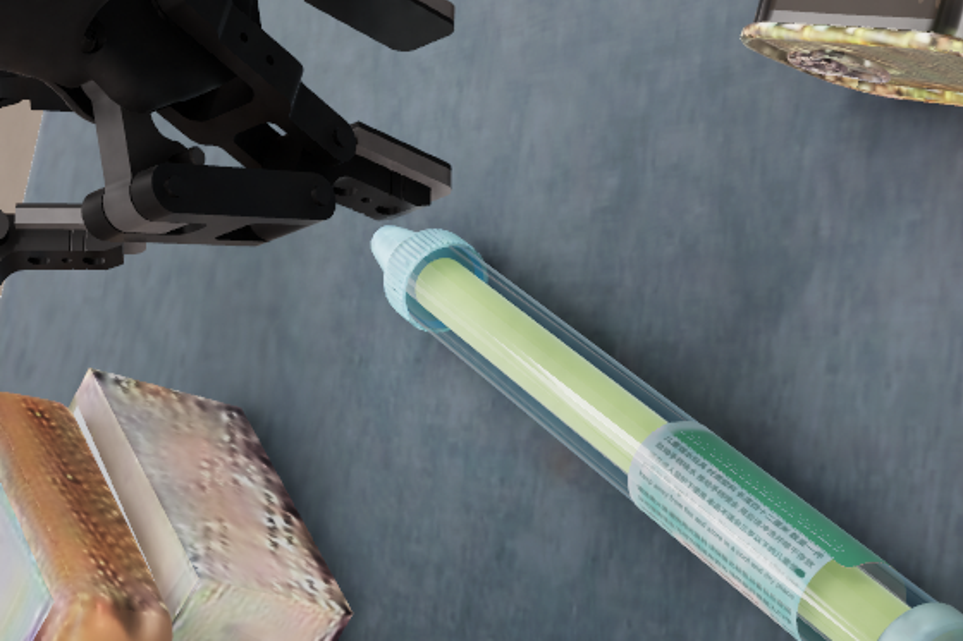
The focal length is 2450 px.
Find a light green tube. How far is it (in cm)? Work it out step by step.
Position in the image: (712, 504)
Edge pixels: (633, 501), (694, 420)
Size in pixels = √((694 − 633)² + (501 − 420)²) = 101 px
True size ≈ 2.7 cm
Distance = focal length × true size ÷ size in pixels = 2450 × 2.7 ÷ 101 = 65.5 cm
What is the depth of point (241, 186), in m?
0.57
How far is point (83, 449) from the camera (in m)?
0.83
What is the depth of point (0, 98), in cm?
76.2
